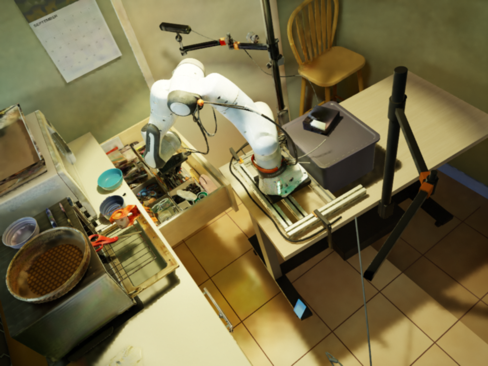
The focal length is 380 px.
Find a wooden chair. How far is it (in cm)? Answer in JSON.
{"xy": [345, 61], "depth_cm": 256.3}
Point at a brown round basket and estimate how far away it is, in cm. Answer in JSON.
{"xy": [40, 256], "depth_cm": 122.9}
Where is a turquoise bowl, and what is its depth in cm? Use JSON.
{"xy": [108, 183], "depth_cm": 178.5}
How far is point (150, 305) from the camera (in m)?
1.336
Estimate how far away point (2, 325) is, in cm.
139.0
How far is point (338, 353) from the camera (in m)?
1.990
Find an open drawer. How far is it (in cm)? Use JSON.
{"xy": [194, 215], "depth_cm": 172.8}
